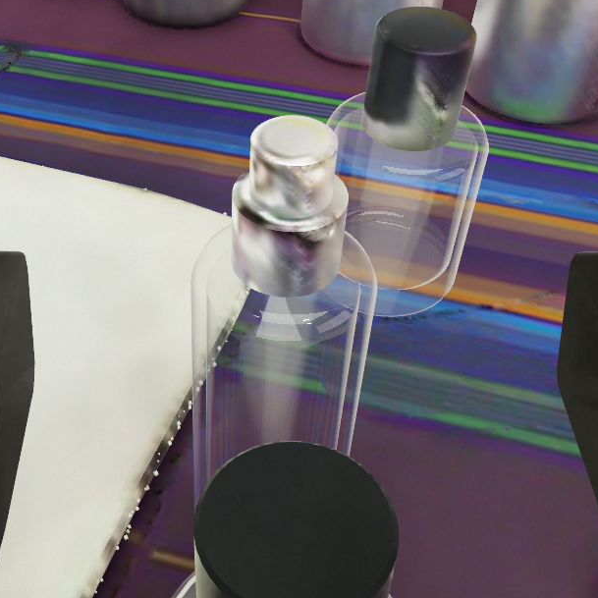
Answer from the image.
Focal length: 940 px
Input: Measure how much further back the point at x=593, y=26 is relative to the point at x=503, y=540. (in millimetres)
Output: 90mm
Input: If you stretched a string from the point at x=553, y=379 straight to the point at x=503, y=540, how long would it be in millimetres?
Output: 51mm
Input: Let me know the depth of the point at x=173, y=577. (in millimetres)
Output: 201mm
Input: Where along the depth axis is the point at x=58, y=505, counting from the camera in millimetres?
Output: 202mm
